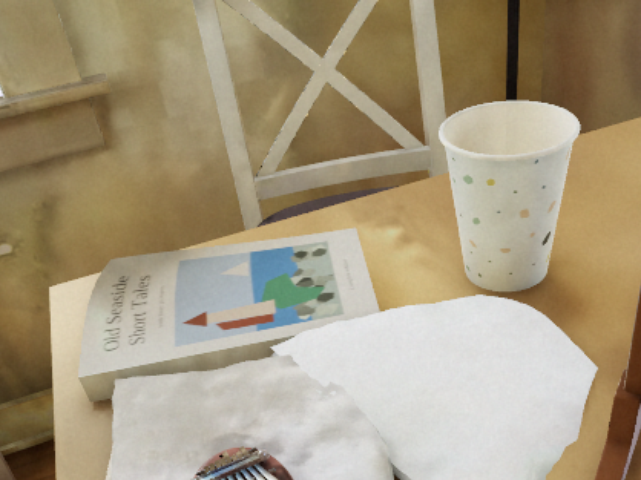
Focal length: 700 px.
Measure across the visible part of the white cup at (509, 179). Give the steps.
Actual size: about 13.2 cm
Edges: (509, 101), (509, 290)
Size in the image = 290 - 101 = 189 px
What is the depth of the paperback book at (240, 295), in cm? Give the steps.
Actual size: about 19.8 cm
Edges: (82, 336), (366, 263)
Size in the image = sqrt((366 - 82)^2 + (336 - 263)^2) = 293 px
Distance = focal length * actual size / size in the image = 700 * 19.8 / 293 = 47.3 cm
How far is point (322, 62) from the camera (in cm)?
111.3
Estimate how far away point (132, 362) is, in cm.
44.8
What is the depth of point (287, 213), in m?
1.171
